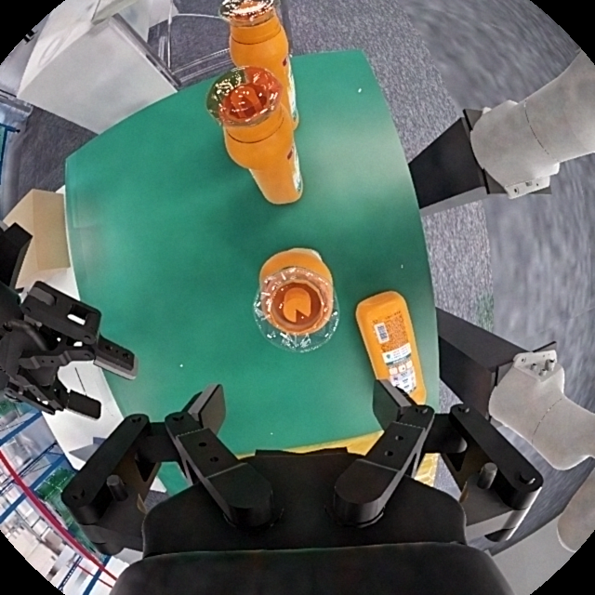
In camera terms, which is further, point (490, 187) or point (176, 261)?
point (176, 261)

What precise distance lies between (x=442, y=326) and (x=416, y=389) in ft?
1.262

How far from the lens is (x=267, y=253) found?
0.460 m

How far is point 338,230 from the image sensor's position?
44.8 centimetres

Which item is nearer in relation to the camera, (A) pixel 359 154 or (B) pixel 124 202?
(A) pixel 359 154

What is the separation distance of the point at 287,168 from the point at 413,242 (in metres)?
0.288

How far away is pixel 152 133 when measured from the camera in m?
0.427

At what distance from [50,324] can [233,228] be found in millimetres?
374

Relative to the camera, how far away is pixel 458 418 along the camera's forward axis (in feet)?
0.264

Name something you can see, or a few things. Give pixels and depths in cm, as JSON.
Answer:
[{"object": "orange bottle", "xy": [399, 358], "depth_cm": 40.7}]

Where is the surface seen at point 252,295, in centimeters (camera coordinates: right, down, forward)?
(-8.3, -0.4, 47.4)

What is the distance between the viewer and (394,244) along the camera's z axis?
446 millimetres

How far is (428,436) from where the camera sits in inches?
3.42

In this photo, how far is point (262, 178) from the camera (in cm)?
28.4

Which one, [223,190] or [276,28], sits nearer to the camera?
[276,28]

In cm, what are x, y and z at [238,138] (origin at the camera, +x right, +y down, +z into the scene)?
(-5.3, -14.4, 20.0)

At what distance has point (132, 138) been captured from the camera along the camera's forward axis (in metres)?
0.429

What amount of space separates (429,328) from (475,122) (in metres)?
0.416
